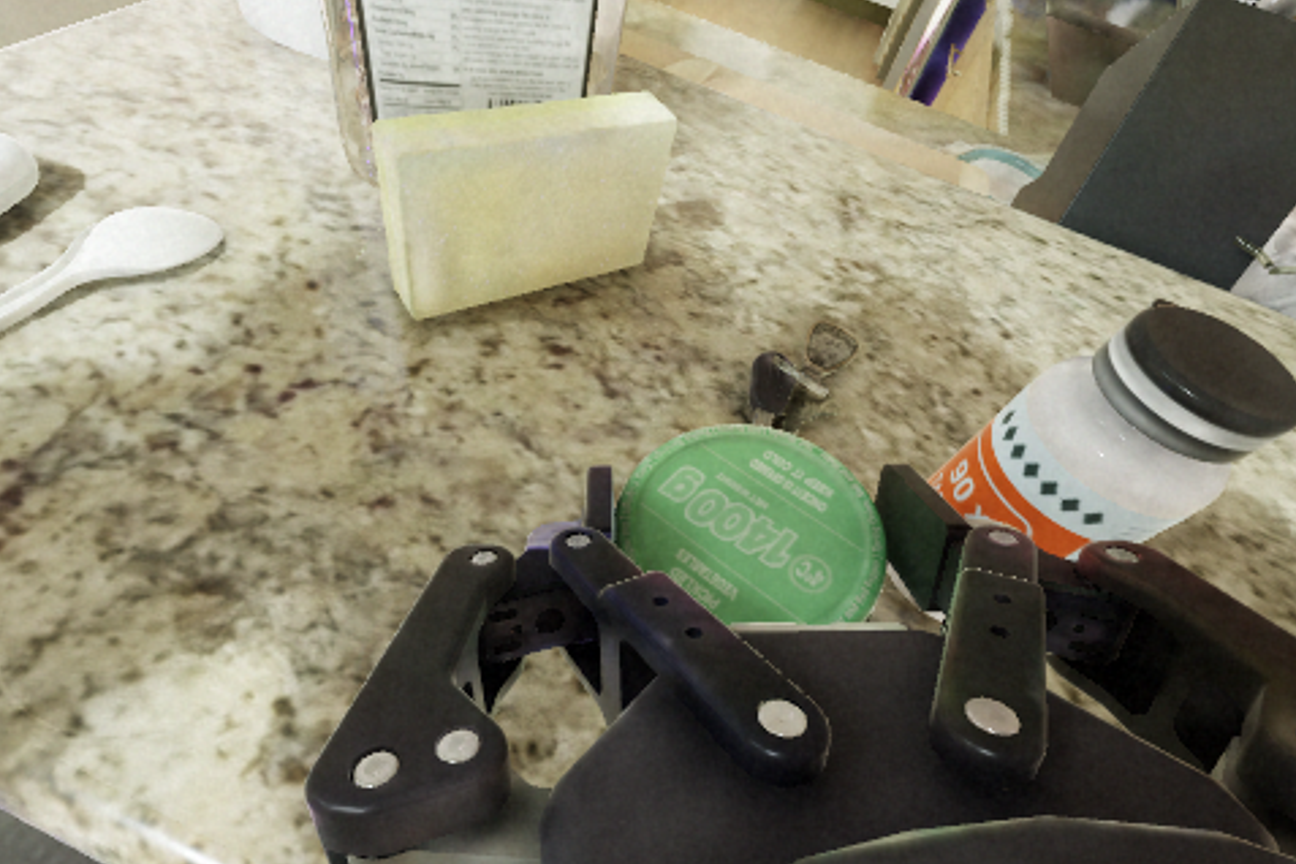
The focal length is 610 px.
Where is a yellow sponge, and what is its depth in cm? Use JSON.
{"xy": [561, 175], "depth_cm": 23.0}
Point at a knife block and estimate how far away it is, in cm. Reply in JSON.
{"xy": [1210, 99], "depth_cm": 40.0}
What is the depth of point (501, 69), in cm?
25.2
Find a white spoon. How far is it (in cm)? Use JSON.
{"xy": [112, 243], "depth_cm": 22.4}
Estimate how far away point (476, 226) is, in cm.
22.8
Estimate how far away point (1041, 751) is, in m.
0.07
